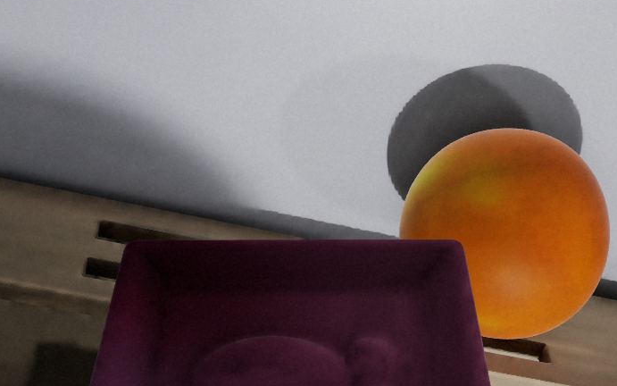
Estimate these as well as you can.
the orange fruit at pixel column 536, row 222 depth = 10.7 in
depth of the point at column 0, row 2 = 11.8 in
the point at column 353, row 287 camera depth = 5.4 in
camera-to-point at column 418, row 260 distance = 5.5 in
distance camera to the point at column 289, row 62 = 12.2 in
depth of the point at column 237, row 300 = 5.4 in
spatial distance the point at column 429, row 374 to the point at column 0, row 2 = 9.0 in
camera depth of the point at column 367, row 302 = 5.3 in
